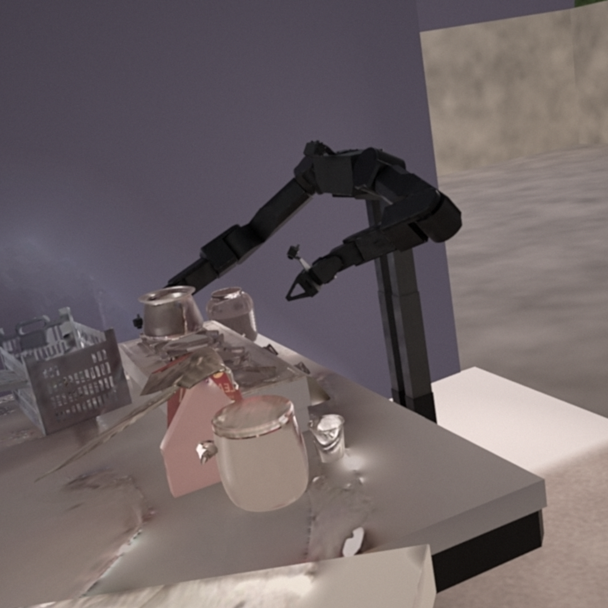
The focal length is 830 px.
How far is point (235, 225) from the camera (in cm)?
274.5
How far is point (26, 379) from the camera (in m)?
2.246
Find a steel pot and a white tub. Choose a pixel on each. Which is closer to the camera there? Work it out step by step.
Steel pot: pixel (164, 316), depth ~ 231.0 cm
White tub: pixel (250, 462), depth ~ 158.1 cm
Depths: 158.1 < 231.0
Closer to the camera: white tub
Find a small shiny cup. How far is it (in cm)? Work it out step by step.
Position in the image: (332, 450)
Edge pixels: (325, 415), (325, 462)
Span in the image = 462 - 415 = 47 px
Physical span ~ 10.7 cm
Depth = focal length * physical span / span in the image = 830 * 10.7 / 47 = 189.0 cm
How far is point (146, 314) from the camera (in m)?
2.337
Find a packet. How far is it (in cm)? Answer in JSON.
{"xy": [190, 417], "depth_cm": 176.2}
